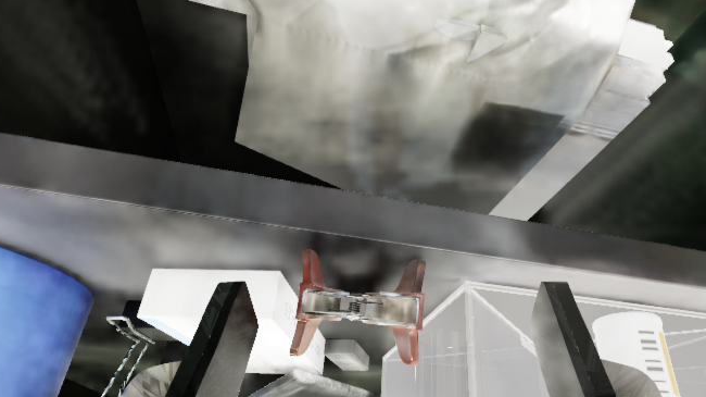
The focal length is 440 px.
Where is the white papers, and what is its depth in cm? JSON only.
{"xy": [356, 72], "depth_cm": 46.2}
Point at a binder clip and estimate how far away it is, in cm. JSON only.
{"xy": [138, 330], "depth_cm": 21.6}
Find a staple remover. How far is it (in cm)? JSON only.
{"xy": [390, 306], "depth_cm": 17.5}
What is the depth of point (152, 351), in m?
0.324
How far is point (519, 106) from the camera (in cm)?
47.8
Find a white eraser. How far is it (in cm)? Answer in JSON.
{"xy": [338, 349], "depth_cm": 26.9}
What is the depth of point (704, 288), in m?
0.188
